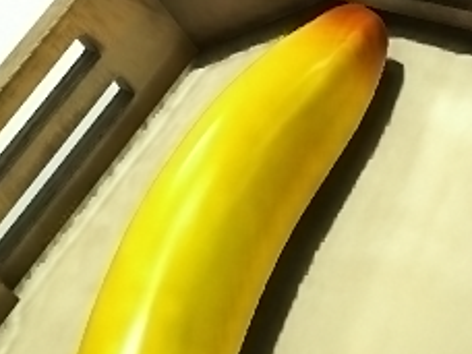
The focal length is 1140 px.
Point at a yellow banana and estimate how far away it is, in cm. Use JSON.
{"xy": [150, 342], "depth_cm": 24.7}
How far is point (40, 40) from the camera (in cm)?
32.0
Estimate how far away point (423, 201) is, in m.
0.273
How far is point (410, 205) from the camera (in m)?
0.275
